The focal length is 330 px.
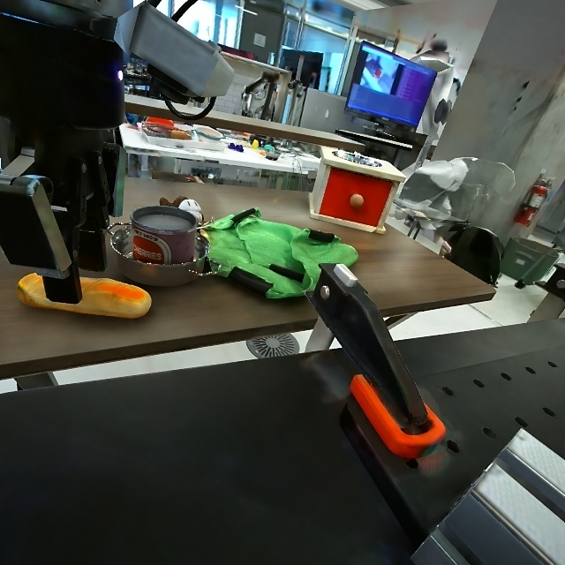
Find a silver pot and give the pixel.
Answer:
(125, 246)

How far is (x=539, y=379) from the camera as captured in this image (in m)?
0.200

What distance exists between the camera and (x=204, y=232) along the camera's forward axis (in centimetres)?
45.3

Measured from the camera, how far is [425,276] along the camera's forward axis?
497 millimetres

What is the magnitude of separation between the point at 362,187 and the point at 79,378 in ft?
3.315

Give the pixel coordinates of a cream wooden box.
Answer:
[358, 202]

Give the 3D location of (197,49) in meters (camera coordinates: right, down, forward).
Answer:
(-0.038, -0.105, 0.148)

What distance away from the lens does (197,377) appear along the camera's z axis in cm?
16.1

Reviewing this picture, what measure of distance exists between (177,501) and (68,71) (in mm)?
210

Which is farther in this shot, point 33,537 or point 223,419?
point 223,419

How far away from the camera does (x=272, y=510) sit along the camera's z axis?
11.7 cm

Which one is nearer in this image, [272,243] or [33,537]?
[33,537]

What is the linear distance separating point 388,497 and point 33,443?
134 millimetres

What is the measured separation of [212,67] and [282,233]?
341mm

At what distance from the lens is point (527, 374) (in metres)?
0.201

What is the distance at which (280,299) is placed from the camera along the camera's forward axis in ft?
1.175

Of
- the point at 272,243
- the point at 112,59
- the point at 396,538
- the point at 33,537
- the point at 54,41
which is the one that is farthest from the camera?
the point at 272,243

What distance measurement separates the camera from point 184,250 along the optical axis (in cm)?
33.5

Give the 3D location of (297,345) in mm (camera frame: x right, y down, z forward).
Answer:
(62, 268, 1391)
